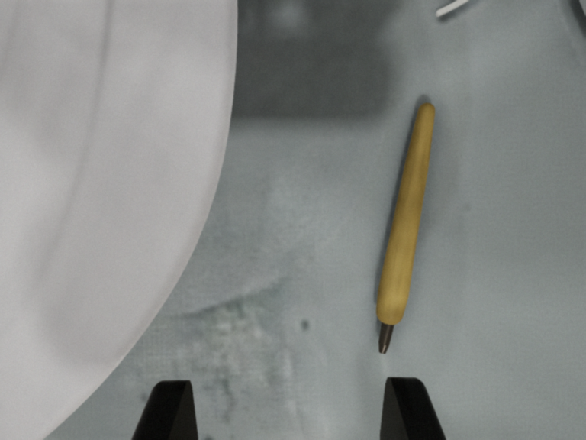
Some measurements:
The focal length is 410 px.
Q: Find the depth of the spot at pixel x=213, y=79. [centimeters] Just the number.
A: 12
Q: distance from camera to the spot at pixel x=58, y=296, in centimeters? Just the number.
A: 12
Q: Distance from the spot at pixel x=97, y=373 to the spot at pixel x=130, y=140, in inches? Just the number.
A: 3
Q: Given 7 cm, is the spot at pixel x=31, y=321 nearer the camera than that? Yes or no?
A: No.
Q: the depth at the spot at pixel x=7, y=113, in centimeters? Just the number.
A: 12
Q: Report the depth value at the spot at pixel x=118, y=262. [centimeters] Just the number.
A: 12
